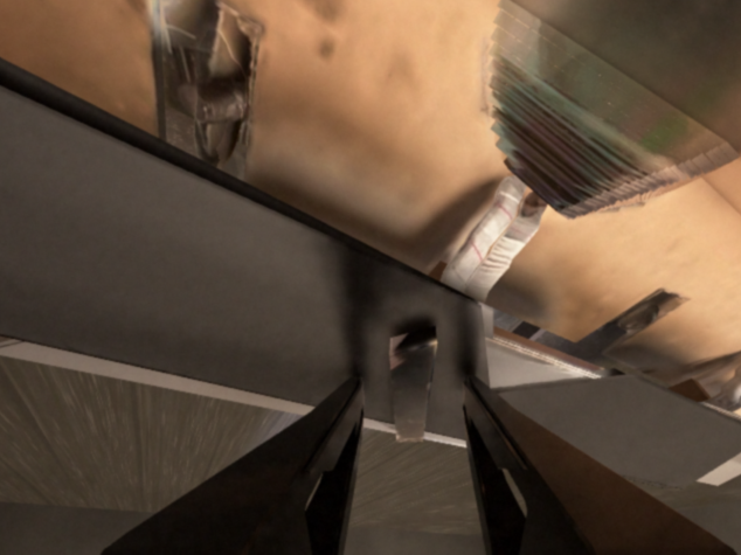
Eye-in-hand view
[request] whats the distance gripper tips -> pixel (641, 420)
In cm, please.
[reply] 12.4
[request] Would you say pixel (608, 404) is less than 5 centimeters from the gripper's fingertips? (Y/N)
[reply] N
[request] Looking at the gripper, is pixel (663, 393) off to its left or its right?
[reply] right
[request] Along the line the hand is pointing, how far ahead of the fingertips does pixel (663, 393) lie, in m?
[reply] 0.008
